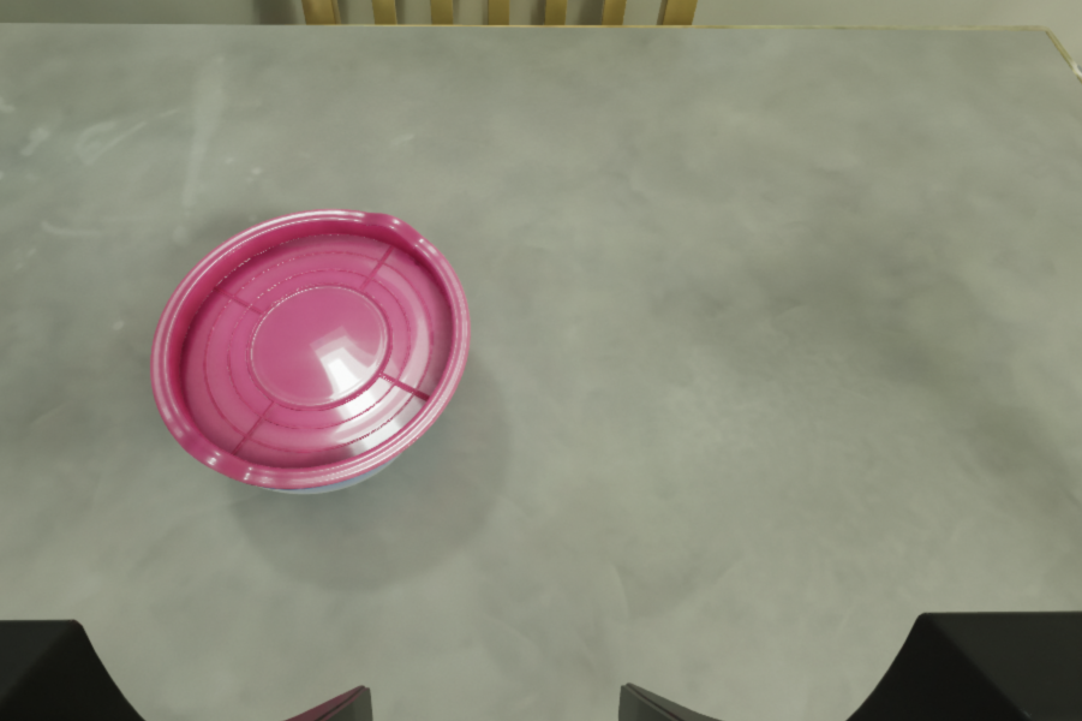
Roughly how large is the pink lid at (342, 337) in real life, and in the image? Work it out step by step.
Physical size ≈ 17.5 cm
Edge pixels: (155, 400), (465, 297)
Apparent size = √((465 - 155)² + (400 - 297)²) = 327 px
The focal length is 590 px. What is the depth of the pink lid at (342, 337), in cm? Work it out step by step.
Distance from the camera = focal length × physical size / apparent size = 590 × 17.5 / 327 = 31.6 cm
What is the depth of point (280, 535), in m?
0.366
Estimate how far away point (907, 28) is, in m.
0.610
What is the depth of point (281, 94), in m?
0.553
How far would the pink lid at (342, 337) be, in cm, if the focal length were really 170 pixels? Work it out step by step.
Distance from the camera = focal length × physical size / apparent size = 170 × 17.5 / 327 = 9.1 cm
